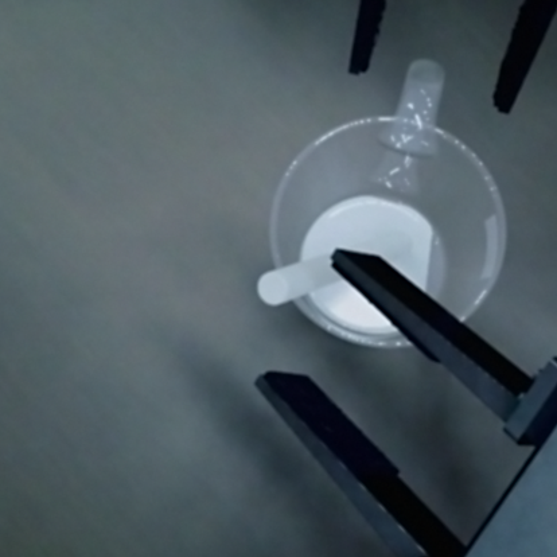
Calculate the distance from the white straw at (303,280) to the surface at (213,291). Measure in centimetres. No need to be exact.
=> It's about 13cm.
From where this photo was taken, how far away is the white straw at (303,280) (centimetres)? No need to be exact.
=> Somewhere near 55cm.
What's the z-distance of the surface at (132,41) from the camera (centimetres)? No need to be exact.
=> About 68cm.
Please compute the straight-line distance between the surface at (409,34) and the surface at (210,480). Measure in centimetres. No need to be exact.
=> Roughly 21cm in a straight line.
